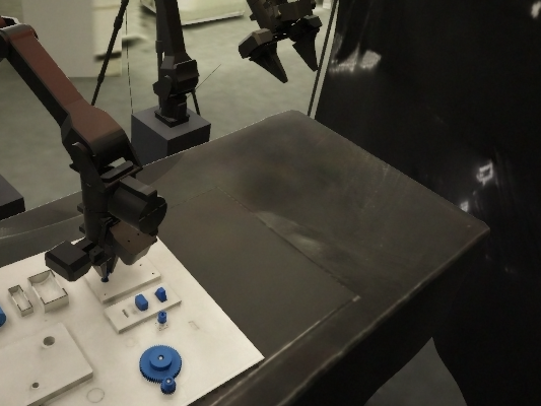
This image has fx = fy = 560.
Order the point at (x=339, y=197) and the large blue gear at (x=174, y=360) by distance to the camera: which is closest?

large blue gear at (x=174, y=360)

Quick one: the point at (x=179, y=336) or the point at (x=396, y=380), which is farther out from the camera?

point at (x=396, y=380)

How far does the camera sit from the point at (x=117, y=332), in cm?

87.2

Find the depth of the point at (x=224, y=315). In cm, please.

93.4

